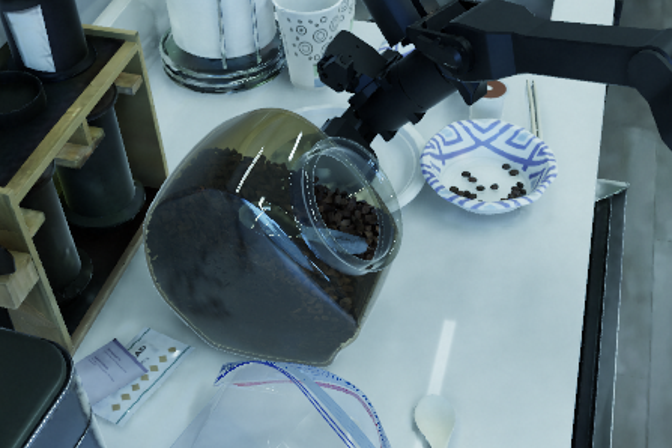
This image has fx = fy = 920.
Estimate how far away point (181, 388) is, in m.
0.851
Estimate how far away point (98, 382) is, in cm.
84.5
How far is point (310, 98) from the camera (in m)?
1.170
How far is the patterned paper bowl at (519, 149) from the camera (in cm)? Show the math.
Real span ≈ 15.0 cm
Edge pixels: (421, 166), (557, 166)
Span in pixels = 557 - 421 = 136 px
Distance from the camera = focal length * real span / span in pixels = 920 * 15.0 / 136 = 101.5 cm
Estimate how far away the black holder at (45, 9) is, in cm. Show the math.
Real span ≈ 6.6 cm
Edge pixels: (3, 30), (78, 13)
Span in pixels = sqrt((78 - 3)^2 + (30 - 13)^2) = 77 px
Distance from the camera = focal length * real span / span in pixels = 920 * 6.6 / 77 = 78.9 cm
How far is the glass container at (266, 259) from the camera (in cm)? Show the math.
Real span ≈ 21.1 cm
Edge pixels: (162, 185), (381, 291)
Span in pixels = sqrt((381 - 162)^2 + (291 - 185)^2) = 243 px
Distance from the camera = focal length * real span / span in pixels = 920 * 21.1 / 243 = 79.9 cm
